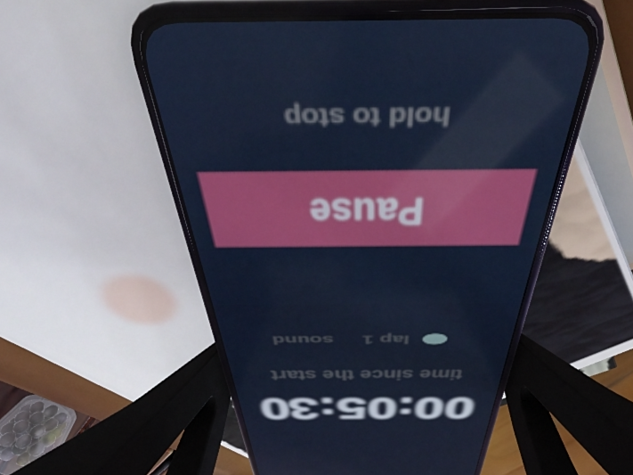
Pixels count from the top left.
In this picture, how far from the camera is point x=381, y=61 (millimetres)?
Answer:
It's 63 mm away.
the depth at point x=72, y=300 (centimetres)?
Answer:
I'd estimate 14.8 cm.
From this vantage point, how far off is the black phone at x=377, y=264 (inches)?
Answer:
About 3.3 in.
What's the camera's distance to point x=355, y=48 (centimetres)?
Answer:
About 6.2 cm from the camera.
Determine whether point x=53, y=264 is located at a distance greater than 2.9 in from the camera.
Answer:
Yes.
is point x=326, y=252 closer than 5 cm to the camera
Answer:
No.
